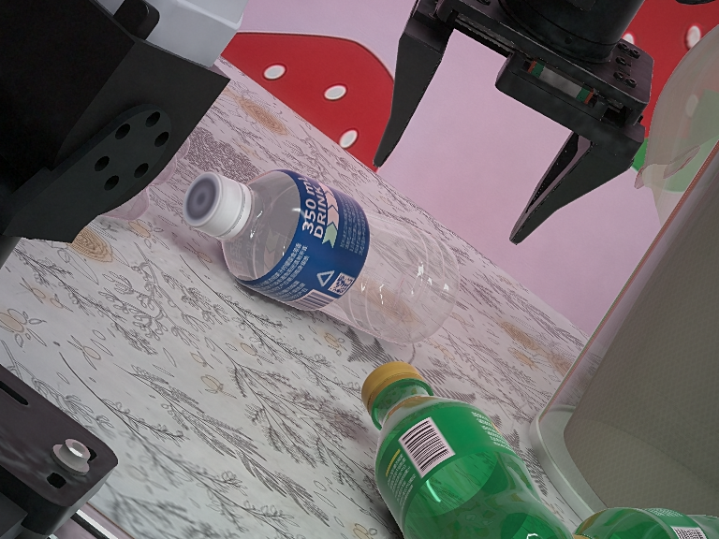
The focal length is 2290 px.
### Depth-wise, which is further back, the point at <466, 326> or the plastic bottle located at <365, 267>? Reply in plain English.
It would be the point at <466, 326>.

### The point at <125, 200> nearer to the lens than the point at <190, 257>? (Y/N)
Y

### Which has the larger distance to the camera, the point at <36, 177> or the point at <476, 151>? Reply in plain English.
the point at <476, 151>

### If I'm looking through this camera, how far away is the point at <569, 65>? Give it in millimetres. Reply in plain English.
I'd say 1008 millimeters.

### Can you measure the point at <184, 427> to the plastic bottle located at <365, 267>? Give it in millimetres. Reply in plain English.
It's about 231 millimeters.

